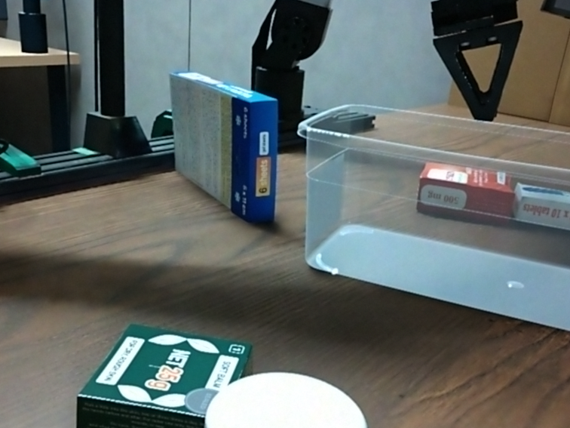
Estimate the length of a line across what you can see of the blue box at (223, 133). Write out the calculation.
Real span ≈ 10.7 cm
Endpoints: (223, 81), (223, 203)
Apparent span = 203 - 81 = 122 px
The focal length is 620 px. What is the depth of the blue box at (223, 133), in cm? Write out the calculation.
Distance from the camera = focal length × real span / apparent span = 620 × 10.7 / 122 = 54.4 cm
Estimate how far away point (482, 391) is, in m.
0.325
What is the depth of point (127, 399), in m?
0.254
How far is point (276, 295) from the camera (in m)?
0.409
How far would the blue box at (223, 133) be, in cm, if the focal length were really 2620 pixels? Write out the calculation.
Distance from the camera = focal length × real span / apparent span = 2620 × 10.7 / 122 = 229.8 cm
